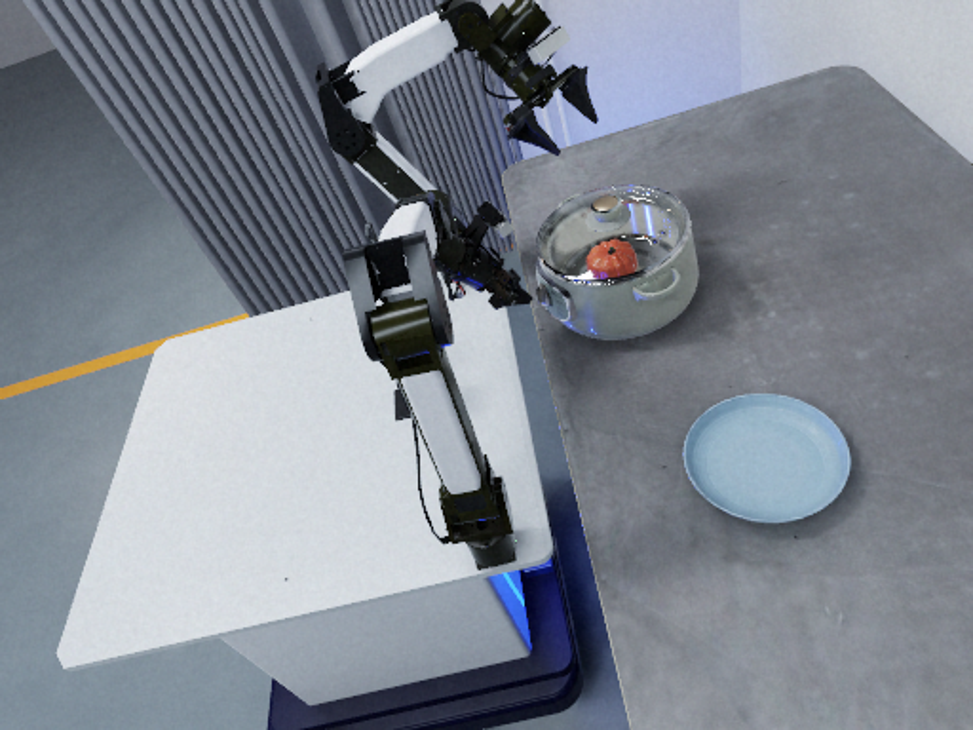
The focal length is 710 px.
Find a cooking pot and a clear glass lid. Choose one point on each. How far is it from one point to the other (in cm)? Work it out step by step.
Cooking pot: at (652, 289), depth ~ 104.4 cm
Clear glass lid: at (609, 217), depth ~ 106.4 cm
Gap in the image plane ~ 12.6 cm
Depth gap = 106.4 - 104.4 = 2.0 cm
Straight-line distance = sqrt(gap in the image plane**2 + depth gap**2) = sqrt(12.6**2 + 2.0**2) = 12.8 cm
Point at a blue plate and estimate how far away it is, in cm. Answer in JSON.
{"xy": [804, 447], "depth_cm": 91.8}
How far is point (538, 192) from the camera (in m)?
1.482
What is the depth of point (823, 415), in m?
0.914
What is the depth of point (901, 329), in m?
1.003
